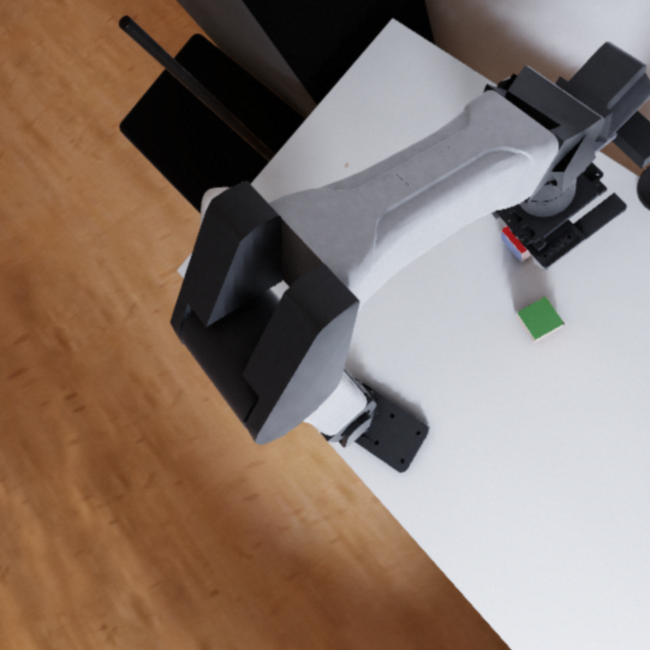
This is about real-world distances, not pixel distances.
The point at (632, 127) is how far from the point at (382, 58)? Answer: 42.1 centimeters
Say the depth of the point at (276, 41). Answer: 67.6 centimeters
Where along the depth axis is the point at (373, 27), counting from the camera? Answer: 77.7 centimeters
